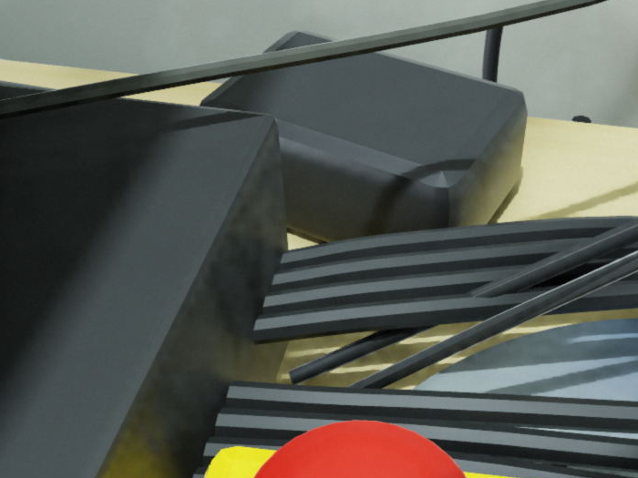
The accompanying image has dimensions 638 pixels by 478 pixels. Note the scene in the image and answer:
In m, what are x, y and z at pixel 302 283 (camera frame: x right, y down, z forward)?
(-0.005, 0.013, 0.261)

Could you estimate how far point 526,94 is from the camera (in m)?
1.830

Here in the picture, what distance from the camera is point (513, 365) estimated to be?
27.5 cm

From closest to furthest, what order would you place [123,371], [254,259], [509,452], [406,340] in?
[123,371] < [509,452] < [254,259] < [406,340]

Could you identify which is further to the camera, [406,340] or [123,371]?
[406,340]

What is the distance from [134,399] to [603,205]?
22.5 cm

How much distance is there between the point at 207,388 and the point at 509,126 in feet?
0.509

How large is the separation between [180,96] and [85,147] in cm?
17.9

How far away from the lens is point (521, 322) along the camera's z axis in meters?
0.230

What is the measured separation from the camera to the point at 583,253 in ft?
0.799

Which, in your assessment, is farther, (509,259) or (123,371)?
(509,259)

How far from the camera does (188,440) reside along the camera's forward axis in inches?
8.09

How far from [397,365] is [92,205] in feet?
0.285

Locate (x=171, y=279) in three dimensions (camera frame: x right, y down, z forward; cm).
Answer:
(-3.2, 0.9, 19.8)

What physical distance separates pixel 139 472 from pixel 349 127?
160 mm

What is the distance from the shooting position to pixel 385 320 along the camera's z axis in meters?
0.247

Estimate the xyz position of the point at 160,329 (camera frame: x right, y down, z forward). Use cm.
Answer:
(-3.2, 1.8, 18.7)

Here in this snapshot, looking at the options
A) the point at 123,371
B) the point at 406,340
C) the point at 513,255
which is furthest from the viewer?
the point at 406,340

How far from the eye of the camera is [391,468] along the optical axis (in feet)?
0.460

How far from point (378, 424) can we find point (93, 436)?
53mm

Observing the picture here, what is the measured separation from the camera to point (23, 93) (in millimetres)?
257

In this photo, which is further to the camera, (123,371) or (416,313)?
(416,313)

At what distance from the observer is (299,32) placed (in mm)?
359
